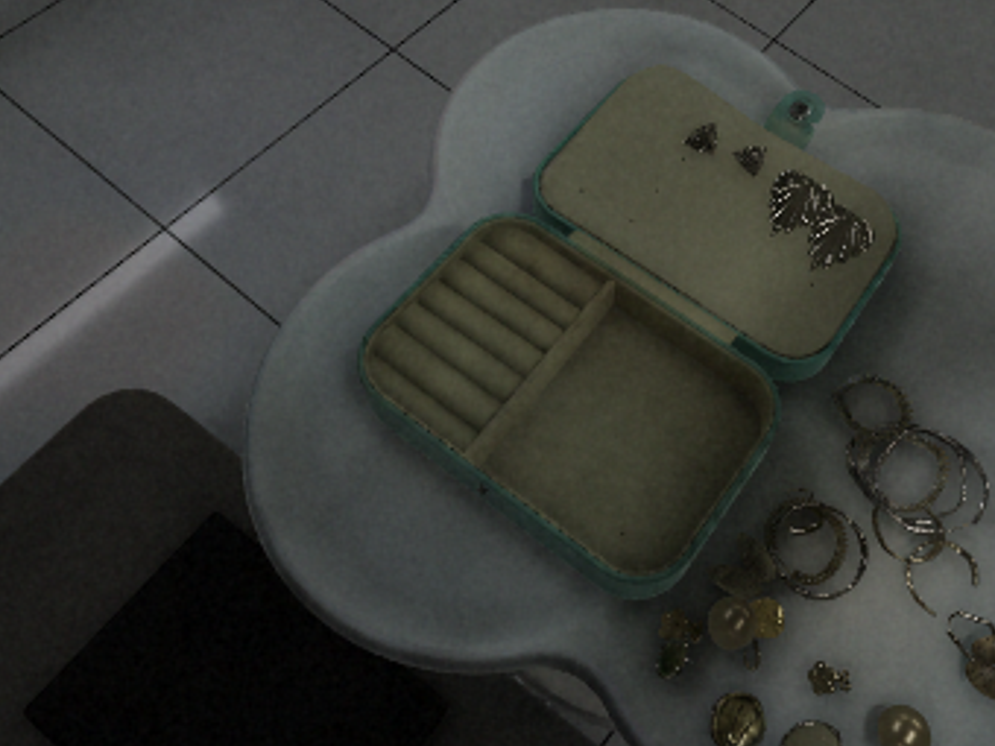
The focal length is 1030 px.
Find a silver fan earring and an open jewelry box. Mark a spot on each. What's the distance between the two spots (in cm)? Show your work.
Silver fan earring: at (800, 209), depth: about 47.5 cm
Open jewelry box: at (519, 311), depth: about 43.8 cm
Difference in the image plane: about 13.3 cm
Depth difference = 47.5 - 43.8 = 3.7 cm
Total distance = sqrt(difference in the image plane^2 + depth difference^2) = sqrt(13.3^2 + 3.7^2) = 13.8 cm
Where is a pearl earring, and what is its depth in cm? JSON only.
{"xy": [902, 741], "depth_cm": 37.0}
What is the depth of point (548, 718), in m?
0.646
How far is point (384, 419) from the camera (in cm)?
42.3
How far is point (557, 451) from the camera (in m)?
0.427
